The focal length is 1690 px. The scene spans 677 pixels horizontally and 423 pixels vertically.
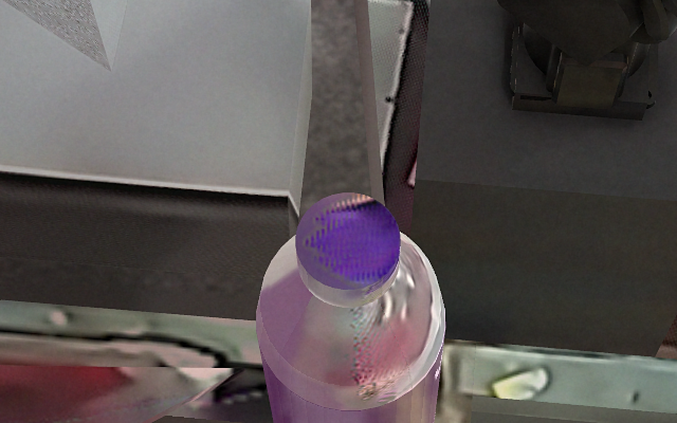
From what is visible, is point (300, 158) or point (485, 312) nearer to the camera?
point (485, 312)

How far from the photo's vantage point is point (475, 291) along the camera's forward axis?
868 millimetres

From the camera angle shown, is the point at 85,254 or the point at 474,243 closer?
the point at 474,243

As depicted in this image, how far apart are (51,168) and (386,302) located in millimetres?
1156

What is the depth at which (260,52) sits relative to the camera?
1678 millimetres

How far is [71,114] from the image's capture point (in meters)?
1.649

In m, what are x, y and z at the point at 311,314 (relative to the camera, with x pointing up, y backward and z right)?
(-0.031, -0.512, -0.008)

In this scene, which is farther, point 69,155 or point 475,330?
point 69,155

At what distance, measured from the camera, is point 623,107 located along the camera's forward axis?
74.9 cm

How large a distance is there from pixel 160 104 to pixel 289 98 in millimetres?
126

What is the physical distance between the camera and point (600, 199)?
0.749 meters

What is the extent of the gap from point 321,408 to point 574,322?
0.375m

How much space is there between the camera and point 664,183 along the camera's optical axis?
74.7 cm

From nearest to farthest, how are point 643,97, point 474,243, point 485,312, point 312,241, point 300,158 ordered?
point 312,241 → point 643,97 → point 474,243 → point 485,312 → point 300,158

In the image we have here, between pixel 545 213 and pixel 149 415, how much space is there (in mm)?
206

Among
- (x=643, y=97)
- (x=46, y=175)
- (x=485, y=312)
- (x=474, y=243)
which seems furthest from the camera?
(x=46, y=175)

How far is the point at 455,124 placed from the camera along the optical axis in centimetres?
75.9

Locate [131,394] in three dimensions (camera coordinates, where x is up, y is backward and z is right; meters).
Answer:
(-0.075, -0.694, -0.085)

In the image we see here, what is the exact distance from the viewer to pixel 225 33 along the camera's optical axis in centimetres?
168.6

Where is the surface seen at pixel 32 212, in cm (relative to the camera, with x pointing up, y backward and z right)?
(-0.1, -170.5, -30.9)

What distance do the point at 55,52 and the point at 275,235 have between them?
28.5 cm

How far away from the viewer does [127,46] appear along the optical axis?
1.680 metres

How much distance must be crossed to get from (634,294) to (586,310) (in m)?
0.035
